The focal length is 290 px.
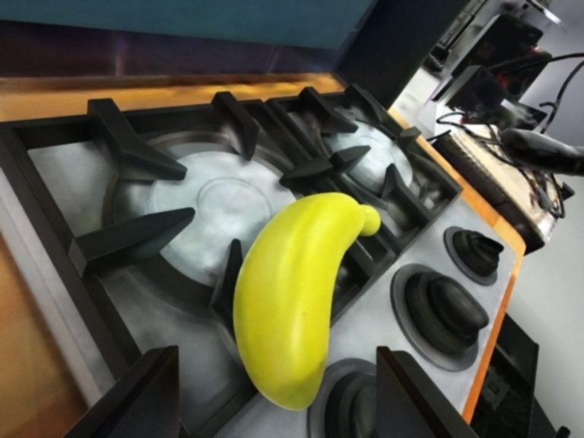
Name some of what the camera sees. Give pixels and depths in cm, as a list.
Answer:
- stove knob (450, 328): 14.5 cm
- yellow banana (296, 333): 7.2 cm

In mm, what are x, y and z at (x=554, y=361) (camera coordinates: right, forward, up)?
(1053, 1170, -572)

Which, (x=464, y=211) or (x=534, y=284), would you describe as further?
(x=534, y=284)

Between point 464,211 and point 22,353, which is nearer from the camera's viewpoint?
point 22,353

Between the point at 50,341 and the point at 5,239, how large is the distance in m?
0.042

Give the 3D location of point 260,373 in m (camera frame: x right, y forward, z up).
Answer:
(-0.008, 0.073, -0.039)

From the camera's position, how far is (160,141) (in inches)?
5.66

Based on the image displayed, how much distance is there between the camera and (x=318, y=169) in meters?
0.164

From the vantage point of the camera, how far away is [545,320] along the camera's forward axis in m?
1.311

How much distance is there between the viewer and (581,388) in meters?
1.146

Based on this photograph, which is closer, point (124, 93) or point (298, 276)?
point (298, 276)

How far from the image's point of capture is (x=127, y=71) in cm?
18.4

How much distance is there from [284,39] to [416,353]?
0.213 meters

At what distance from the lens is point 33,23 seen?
13.8 cm

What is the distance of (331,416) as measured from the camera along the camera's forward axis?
0.105m

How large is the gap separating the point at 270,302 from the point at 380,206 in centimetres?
14.6

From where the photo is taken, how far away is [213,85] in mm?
222

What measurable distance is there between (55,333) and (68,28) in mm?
148
